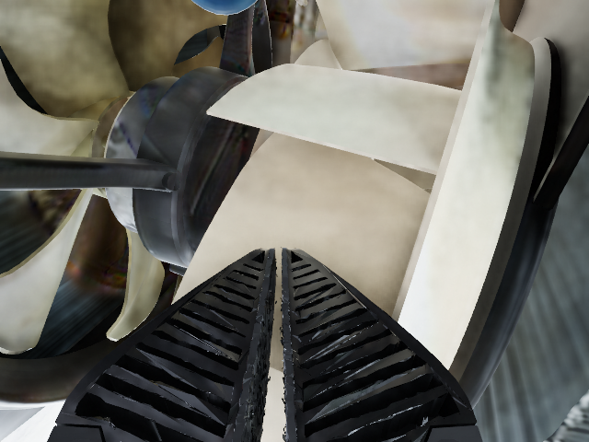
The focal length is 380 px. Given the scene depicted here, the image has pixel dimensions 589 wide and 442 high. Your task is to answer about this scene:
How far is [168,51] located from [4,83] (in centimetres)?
11.2

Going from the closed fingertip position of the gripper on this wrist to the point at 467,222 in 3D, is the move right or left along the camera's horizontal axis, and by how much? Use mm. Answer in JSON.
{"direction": "right", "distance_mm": 50}

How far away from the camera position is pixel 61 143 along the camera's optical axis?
0.641ft

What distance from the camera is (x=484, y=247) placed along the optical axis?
0.103 meters

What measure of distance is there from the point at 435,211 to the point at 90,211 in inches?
9.87

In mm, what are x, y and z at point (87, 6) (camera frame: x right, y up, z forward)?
(-95, 99, 177)

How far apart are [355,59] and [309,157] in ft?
0.270

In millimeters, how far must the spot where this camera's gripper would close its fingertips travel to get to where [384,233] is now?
33

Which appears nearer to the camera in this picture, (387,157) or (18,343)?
(387,157)

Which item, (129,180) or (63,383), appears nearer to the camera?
(129,180)

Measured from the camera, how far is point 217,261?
11.4 cm

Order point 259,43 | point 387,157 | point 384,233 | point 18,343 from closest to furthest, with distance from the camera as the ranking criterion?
point 387,157 < point 384,233 < point 18,343 < point 259,43

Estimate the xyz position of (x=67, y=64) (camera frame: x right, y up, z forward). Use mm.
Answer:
(-111, 77, 189)

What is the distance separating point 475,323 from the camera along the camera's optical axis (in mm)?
110

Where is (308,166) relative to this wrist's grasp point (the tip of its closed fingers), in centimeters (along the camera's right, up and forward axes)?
(0.9, 2.8, 2.8)

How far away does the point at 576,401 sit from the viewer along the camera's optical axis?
106mm

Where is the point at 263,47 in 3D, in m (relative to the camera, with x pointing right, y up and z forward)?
(-0.025, 0.139, 0.307)

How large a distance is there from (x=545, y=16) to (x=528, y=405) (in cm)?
15.3

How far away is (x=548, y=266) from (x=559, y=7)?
3.77 inches

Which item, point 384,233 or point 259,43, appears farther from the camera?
point 259,43

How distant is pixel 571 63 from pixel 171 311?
12.6cm

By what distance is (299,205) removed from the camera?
0.395 ft

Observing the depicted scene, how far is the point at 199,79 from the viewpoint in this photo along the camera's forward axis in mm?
184

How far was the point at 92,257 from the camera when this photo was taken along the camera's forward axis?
28.2cm

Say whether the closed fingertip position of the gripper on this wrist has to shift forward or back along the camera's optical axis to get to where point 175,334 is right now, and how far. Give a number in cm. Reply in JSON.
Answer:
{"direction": "back", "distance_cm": 3.3}

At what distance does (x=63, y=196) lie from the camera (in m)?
0.242

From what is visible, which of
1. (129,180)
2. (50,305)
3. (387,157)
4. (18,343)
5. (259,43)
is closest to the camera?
(387,157)
